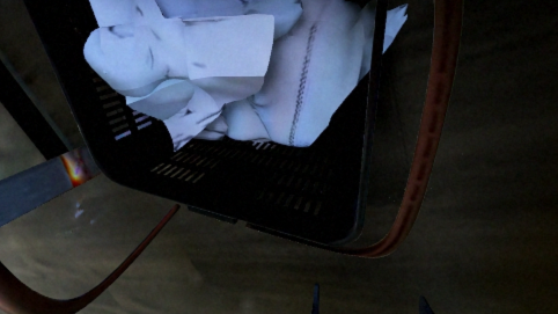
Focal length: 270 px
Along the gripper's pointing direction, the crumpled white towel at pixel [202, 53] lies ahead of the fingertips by 0.236 m.
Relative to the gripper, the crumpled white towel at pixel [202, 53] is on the left.
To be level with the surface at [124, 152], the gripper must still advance 0.274 m.
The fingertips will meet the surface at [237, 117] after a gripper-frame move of 0.129 m left, 0.045 m down and 0.302 m forward.
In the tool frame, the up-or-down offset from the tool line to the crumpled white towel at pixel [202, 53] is 0.048 m up.
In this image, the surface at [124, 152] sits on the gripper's left.
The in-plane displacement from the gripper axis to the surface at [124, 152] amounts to 0.281 m left and 0.085 m down.
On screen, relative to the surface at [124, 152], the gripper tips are lower.
